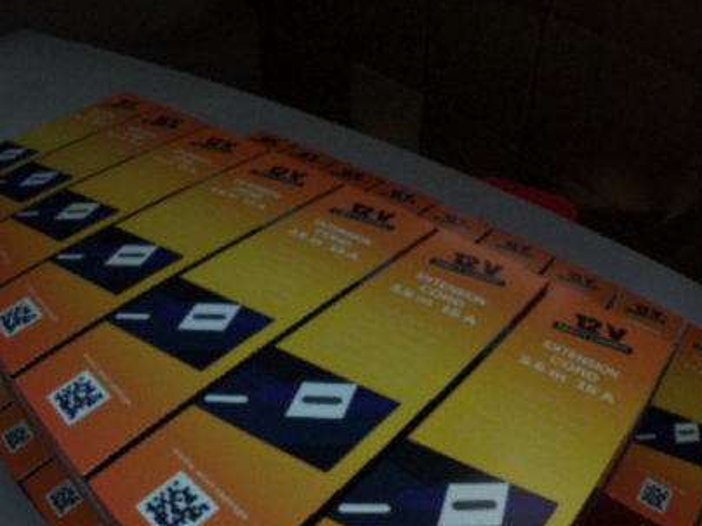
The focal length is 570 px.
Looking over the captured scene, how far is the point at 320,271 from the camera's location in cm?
20.5

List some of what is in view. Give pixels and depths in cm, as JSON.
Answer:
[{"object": "box", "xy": [165, 356], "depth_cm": 17.0}]

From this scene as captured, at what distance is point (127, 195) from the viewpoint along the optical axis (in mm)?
250

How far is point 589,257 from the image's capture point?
0.56m

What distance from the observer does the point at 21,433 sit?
10.18 inches

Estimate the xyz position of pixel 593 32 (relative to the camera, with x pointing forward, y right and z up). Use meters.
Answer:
(1.212, 0.567, 0.566)

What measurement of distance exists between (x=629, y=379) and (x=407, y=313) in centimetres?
7.6

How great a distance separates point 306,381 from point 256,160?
0.475ft

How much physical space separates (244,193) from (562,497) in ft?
0.59

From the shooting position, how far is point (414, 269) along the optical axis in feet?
0.68

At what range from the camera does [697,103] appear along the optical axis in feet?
3.49

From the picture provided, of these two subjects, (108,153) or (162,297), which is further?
(108,153)

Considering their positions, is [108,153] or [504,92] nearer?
[108,153]

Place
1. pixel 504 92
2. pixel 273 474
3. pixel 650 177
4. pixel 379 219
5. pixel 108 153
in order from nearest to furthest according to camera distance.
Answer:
pixel 273 474, pixel 379 219, pixel 108 153, pixel 650 177, pixel 504 92

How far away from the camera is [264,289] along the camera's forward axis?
0.20 metres

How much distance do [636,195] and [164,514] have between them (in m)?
1.38

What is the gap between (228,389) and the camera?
0.525 ft

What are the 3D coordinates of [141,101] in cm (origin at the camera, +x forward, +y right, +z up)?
(34.9, -13.7, 10.7)
